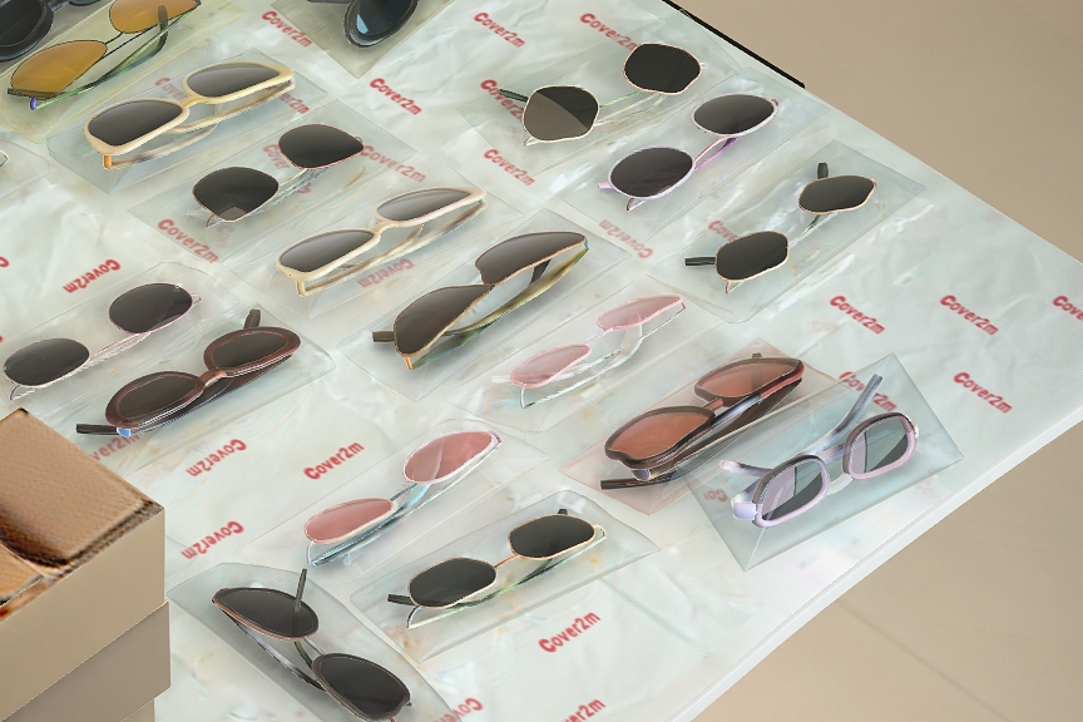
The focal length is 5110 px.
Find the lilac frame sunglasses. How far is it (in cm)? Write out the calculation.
Position in the image: (824, 439)
Endpoints: (790, 403), (849, 518)
Size in the image = √((849 - 790)² + (518 - 403)²) = 129 px
True size ≈ 7.4 cm
Depth = focal length × true size / size in the image = 5110 × 7.4 / 129 = 293.1 cm
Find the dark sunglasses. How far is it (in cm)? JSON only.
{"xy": [340, 657], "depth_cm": 275.4}
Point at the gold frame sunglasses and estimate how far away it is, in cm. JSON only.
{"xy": [555, 256], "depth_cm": 298.7}
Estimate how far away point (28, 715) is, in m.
2.587
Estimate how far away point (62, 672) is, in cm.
258.5
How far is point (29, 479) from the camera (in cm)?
260.0
